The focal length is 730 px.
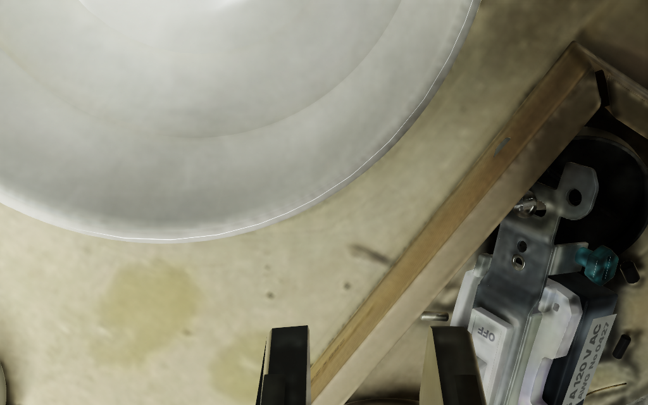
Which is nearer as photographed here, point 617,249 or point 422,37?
point 422,37

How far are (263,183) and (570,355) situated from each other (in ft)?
0.273

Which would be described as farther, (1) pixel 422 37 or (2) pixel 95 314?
(2) pixel 95 314

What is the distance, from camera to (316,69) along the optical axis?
0.182 metres

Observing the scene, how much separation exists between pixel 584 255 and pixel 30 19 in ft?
0.488

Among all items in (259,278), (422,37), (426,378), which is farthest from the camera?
(259,278)

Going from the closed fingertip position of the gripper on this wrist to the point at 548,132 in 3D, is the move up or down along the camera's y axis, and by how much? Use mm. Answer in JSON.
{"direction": "up", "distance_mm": 42}

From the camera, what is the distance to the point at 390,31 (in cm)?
16.9

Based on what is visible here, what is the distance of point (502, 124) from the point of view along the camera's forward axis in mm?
196

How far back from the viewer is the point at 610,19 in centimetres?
18.2

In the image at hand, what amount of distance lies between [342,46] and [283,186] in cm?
4.0

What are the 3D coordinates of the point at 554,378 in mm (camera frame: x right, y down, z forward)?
(56, 43, 178)

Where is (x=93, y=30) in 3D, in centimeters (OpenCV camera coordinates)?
(-6.0, -4.5, 19.1)

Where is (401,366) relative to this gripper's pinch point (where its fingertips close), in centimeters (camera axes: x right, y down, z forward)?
(1.7, 2.4, 10.6)

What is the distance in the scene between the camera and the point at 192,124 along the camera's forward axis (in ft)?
0.621

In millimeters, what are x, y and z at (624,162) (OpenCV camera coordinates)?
(79, -10, 192)

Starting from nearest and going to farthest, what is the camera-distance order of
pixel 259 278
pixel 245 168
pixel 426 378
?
pixel 426 378 < pixel 245 168 < pixel 259 278

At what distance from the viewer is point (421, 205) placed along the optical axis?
209 mm

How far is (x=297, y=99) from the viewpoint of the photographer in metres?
0.183

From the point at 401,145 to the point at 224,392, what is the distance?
0.350 ft

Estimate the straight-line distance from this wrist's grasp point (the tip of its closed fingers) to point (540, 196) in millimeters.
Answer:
69

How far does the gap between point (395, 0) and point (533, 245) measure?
65 mm

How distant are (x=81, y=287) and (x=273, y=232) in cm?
6.8

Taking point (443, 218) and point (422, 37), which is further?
point (443, 218)

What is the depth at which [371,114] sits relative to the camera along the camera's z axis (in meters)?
0.159

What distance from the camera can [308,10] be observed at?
0.184m

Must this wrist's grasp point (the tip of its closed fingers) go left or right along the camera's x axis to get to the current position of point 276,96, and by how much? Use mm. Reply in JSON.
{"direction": "left", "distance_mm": 19}
